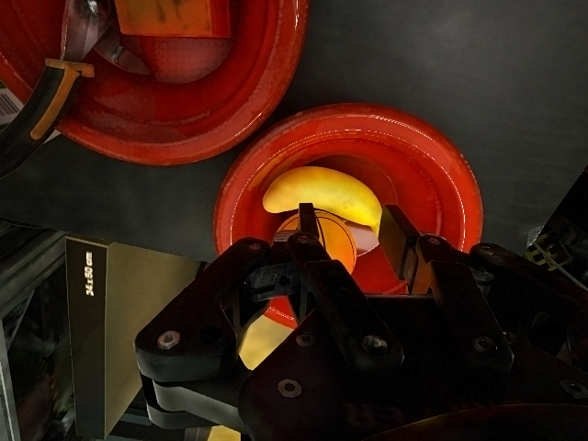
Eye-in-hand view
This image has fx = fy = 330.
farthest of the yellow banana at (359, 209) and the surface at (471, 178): The yellow banana at (359, 209)
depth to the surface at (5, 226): 33.2cm
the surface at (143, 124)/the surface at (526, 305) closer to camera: The surface at (526, 305)
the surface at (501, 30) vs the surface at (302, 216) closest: The surface at (302, 216)
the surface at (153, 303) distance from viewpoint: 56.7cm
